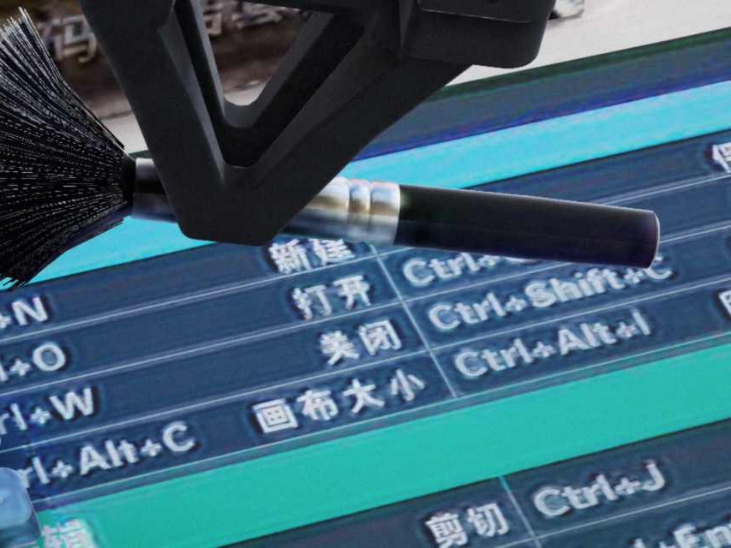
What is the true 3D distance from the fan brush at pixel (16,107) to the point at (445,510)?
=> 12.7 centimeters
What depth would a depth sensor at the camera report for the point at (490,249)?
=> 49.1 centimeters
Give the depth of the point at (141,527) relative to the camera.
=> 55.9 centimeters
i need the depth for the fan brush at pixel (16,107)
=> 49.1 centimeters
Of the two, the point at (500,62) and the point at (184,241), which one is farther back?
=> the point at (184,241)
I need to know: is the point at (708,90) nearer the camera than the point at (445,510) is? (Y/N)
=> N
Find the depth of the point at (660,453).
=> 57.9 centimeters
